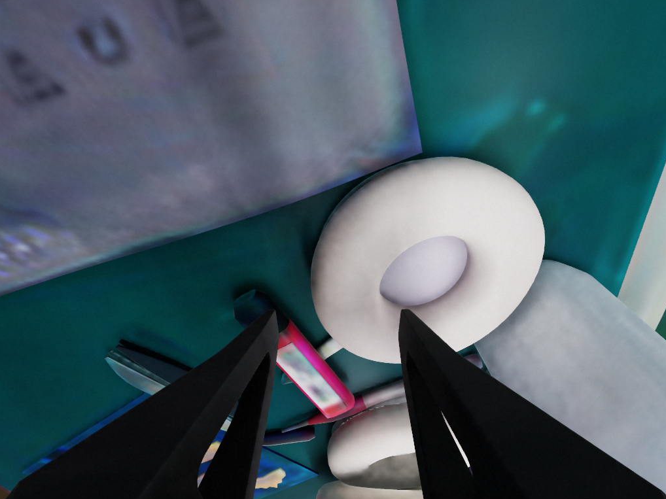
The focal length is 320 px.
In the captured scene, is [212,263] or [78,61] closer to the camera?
[78,61]

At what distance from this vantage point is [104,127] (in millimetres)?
88

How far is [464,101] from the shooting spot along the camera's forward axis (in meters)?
0.114

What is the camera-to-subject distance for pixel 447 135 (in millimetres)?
120

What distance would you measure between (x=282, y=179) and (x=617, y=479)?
9.9 cm

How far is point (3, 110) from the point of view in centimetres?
8.3

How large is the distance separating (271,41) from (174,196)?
0.179 feet

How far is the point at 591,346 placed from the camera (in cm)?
11.8

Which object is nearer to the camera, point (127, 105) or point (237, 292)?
point (127, 105)

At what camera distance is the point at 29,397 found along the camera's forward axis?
6.20 inches

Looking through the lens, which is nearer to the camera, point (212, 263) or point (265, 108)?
point (265, 108)

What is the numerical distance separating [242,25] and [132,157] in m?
0.048

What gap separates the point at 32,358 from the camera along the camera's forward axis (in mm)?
145

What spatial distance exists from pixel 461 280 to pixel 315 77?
0.333ft

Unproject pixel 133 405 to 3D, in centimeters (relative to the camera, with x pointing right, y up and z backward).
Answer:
(-10.6, -8.3, -16.8)

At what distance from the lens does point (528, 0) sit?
0.101 metres

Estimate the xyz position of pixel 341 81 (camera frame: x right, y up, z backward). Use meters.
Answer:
(0.003, 0.048, -0.091)
